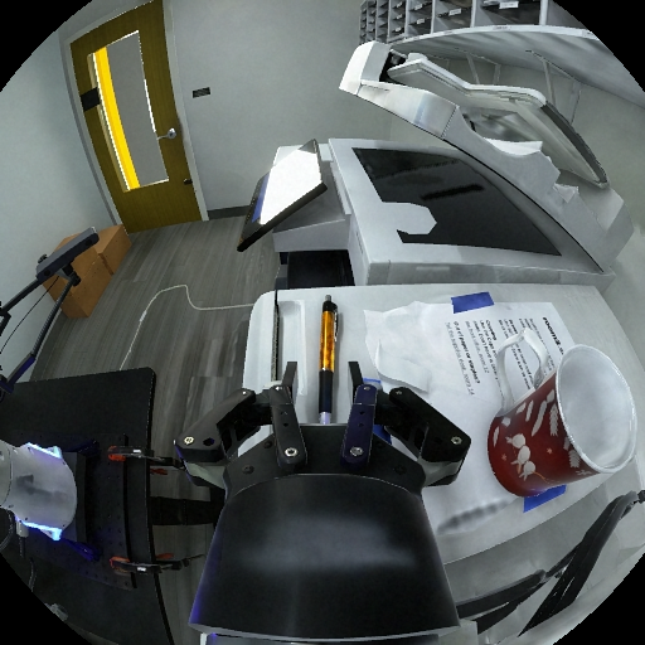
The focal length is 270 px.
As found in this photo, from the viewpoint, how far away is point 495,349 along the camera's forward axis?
23.9 cm

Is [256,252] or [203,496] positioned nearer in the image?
[203,496]

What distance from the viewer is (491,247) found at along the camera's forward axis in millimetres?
323

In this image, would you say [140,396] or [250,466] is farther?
[140,396]

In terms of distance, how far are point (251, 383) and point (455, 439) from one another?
0.177 meters

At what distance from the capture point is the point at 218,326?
4.967 ft

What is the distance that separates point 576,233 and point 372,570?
1.456 ft

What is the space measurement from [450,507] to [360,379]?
123 millimetres

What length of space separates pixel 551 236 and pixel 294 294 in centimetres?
48.5

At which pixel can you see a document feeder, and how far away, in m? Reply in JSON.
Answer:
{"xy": [562, 192], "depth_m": 0.225}

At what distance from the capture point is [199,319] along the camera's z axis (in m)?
1.549

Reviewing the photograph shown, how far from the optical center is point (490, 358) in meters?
0.233

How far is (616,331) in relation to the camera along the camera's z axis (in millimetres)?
246

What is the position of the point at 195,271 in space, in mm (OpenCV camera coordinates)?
(-928, -374, 1831)

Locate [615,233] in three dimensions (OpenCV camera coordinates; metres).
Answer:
(0.481, -0.146, 0.243)

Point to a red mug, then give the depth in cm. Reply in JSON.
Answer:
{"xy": [546, 431], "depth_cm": 11.7}

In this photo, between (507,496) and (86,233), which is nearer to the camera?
(507,496)

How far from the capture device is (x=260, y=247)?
1990mm

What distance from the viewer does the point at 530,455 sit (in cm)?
12.8
